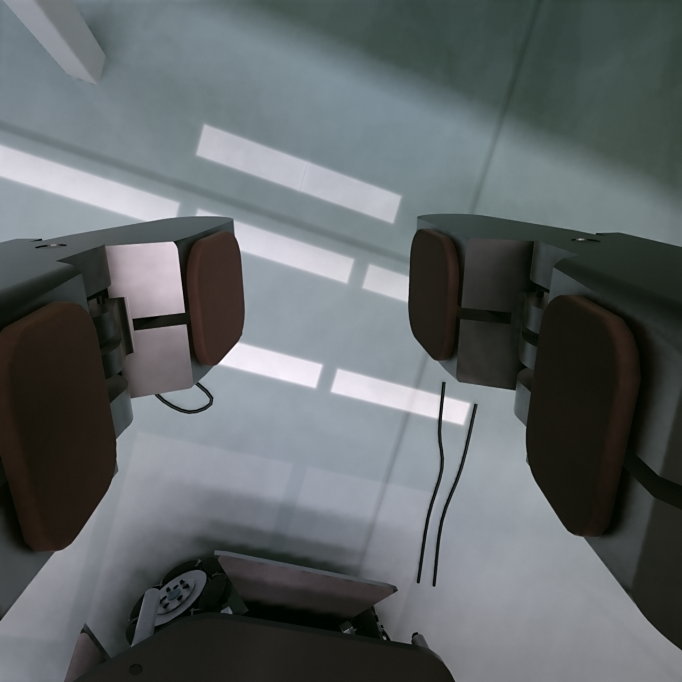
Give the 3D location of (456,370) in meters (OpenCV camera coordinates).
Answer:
(0.026, 0.007, 0.115)

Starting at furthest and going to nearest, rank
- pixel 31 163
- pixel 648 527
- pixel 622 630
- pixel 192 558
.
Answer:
pixel 622 630, pixel 192 558, pixel 31 163, pixel 648 527

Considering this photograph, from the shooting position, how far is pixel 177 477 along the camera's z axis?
2.513ft

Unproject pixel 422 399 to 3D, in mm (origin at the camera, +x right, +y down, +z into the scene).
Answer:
(135, 96, 832)

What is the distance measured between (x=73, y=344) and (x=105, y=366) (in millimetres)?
28

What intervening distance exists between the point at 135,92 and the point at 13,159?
7.08 inches

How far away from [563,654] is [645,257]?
115.8 cm

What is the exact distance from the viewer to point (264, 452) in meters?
0.79

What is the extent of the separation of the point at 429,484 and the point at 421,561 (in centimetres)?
13.8

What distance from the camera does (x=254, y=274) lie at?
2.442 feet

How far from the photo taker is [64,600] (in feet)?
2.49

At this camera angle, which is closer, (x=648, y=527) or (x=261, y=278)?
(x=648, y=527)

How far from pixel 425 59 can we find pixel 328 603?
0.79 metres

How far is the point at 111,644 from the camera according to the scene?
0.78 meters

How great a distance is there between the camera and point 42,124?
658 mm

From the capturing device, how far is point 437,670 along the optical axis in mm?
603

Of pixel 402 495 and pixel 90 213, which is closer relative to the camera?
pixel 90 213

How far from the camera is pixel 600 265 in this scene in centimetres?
7.1

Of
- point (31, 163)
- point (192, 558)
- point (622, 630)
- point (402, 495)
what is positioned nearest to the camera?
point (31, 163)

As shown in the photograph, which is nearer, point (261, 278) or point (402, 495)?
point (261, 278)

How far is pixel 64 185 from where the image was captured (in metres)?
0.67

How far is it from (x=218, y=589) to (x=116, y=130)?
0.63m

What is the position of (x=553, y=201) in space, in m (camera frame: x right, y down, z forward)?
(0.348, -0.228, 0.828)
